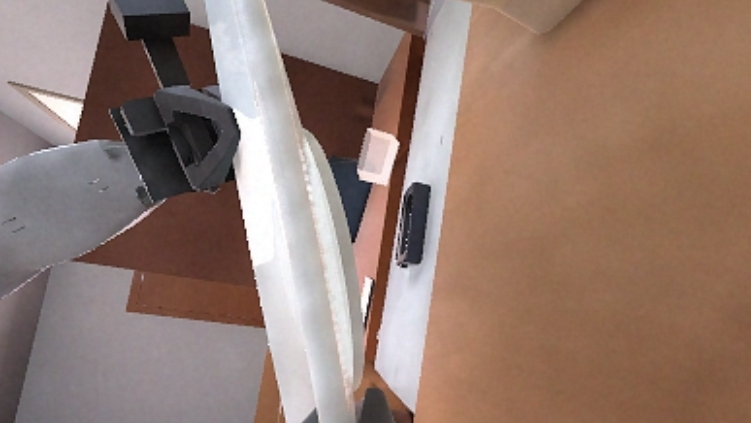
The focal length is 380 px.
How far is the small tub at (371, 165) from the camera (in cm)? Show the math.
True size ≈ 12.9 cm
Edges: (371, 181), (384, 132)
Apparent size = √((384 − 371)² + (181 − 132)²) = 51 px
Distance from the camera = focal length × true size / apparent size = 380 × 12.9 / 51 = 96.1 cm
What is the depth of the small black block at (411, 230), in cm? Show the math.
True size ≈ 11.1 cm
Edges: (407, 267), (418, 182)
Apparent size = √((418 − 407)² + (267 − 182)²) = 86 px
Distance from the camera = focal length × true size / apparent size = 380 × 11.1 / 86 = 49.0 cm
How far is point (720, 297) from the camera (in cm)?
12.9
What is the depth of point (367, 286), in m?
0.960
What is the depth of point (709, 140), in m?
0.142
